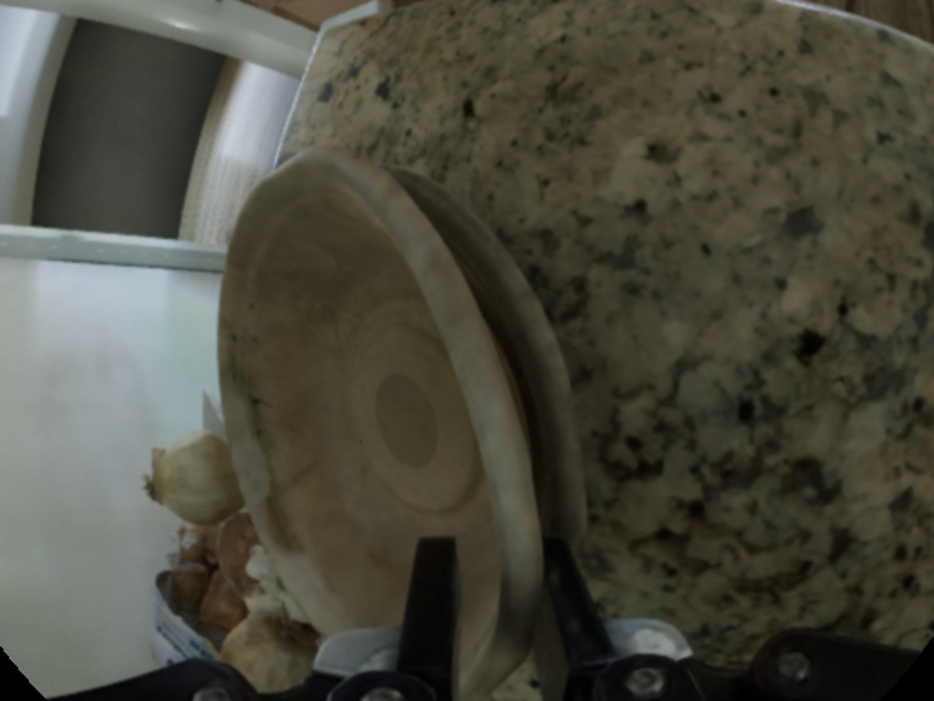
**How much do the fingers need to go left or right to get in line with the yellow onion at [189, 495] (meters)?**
0.229 m to the left

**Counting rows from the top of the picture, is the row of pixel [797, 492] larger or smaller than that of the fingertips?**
Smaller

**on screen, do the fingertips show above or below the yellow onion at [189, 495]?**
Below

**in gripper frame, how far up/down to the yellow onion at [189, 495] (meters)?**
0.096 m down

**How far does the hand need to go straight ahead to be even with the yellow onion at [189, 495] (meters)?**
Around 0.180 m

